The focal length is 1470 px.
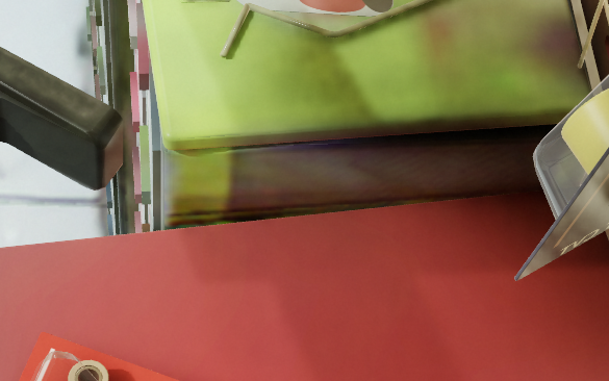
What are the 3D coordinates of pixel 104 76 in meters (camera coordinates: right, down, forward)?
(-0.179, -0.102, 1.314)

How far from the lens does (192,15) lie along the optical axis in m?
0.698

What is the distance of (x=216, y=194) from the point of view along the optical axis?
2.323ft

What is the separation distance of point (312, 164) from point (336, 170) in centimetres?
1.3

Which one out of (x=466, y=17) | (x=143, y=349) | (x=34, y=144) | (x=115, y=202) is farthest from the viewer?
(x=115, y=202)

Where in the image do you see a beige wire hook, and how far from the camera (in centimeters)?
[402,7], 70.6 centimeters

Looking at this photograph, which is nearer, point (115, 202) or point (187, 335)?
point (187, 335)

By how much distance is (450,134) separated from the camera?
0.688 m

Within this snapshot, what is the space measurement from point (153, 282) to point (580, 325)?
199 millimetres

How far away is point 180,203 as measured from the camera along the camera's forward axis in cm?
71.2

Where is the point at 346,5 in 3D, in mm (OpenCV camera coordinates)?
(20, -89, 707)

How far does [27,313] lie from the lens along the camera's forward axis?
662mm

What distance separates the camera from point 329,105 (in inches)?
26.64

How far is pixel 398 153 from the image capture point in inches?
27.22

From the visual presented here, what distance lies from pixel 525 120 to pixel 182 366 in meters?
0.195

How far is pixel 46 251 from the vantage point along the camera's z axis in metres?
0.678

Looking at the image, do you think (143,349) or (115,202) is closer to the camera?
(143,349)

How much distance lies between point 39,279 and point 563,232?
417mm
